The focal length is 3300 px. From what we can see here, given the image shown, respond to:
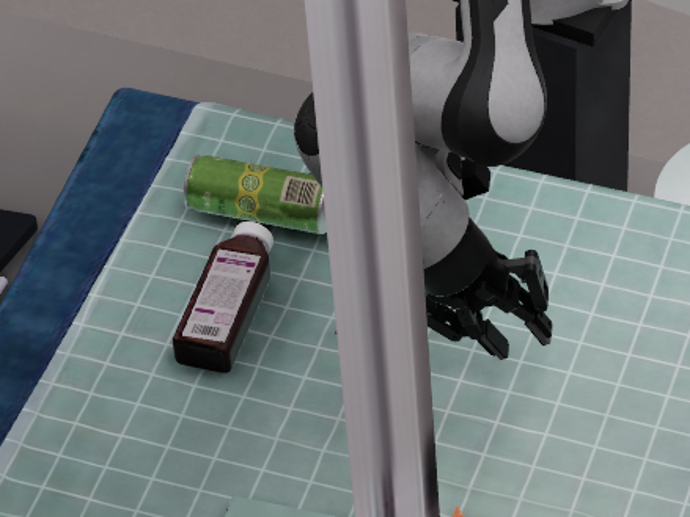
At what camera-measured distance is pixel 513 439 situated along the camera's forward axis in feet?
10.057

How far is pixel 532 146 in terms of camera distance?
355.2 centimetres

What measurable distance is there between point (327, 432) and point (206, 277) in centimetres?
20.3

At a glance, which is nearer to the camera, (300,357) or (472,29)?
(472,29)

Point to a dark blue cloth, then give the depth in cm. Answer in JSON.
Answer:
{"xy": [40, 289], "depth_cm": 321.8}

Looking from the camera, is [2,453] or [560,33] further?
[560,33]

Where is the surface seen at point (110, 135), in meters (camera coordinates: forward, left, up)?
(3.354, 0.238, 0.125)

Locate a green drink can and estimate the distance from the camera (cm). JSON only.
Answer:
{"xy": [271, 194], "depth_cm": 321.7}

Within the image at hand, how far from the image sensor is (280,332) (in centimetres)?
316.6

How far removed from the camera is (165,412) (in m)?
3.106

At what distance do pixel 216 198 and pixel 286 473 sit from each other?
1.060ft

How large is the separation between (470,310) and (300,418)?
205 mm

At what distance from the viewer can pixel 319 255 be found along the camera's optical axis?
323.0 cm

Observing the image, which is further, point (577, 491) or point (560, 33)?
point (560, 33)

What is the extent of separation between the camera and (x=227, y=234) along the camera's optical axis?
3254 mm

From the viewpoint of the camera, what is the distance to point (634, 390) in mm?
3097

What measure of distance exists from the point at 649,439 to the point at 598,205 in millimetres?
299

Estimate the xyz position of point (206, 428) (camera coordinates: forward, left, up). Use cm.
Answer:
(309.1, 12.9, -15.9)

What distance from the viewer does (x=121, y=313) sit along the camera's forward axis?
125.64 inches
